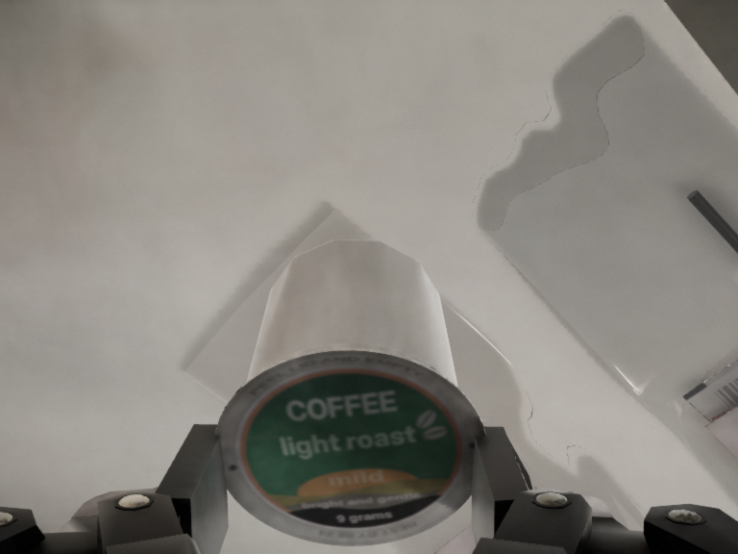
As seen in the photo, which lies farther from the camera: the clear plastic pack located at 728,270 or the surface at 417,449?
the clear plastic pack located at 728,270
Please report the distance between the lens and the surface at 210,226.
about 34.6 centimeters
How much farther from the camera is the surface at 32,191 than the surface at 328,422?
about 15.5 centimeters
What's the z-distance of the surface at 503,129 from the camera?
about 32.3 centimeters
